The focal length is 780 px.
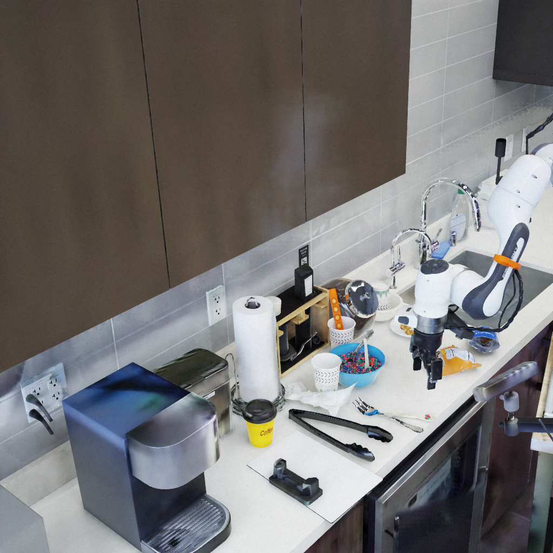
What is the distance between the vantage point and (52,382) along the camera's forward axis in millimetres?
1861

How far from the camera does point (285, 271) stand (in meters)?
2.458

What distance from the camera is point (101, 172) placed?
54.22 inches

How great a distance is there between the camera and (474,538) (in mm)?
2550

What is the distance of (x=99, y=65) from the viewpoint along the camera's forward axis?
1.314m

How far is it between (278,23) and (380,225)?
129.9 centimetres

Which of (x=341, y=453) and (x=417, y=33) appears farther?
(x=417, y=33)

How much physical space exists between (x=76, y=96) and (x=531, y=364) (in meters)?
1.084

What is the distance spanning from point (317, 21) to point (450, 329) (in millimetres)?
831

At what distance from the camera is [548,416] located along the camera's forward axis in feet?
6.898

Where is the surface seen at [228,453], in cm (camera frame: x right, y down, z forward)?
(-12.8, 46.7, 204.8)

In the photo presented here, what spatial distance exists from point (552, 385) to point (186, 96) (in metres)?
1.379

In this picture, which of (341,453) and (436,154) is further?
(436,154)

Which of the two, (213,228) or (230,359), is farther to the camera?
(230,359)

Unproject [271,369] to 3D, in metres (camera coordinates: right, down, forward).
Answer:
(-0.014, 0.258, 2.151)

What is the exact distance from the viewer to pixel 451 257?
3077mm

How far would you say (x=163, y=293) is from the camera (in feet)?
6.804
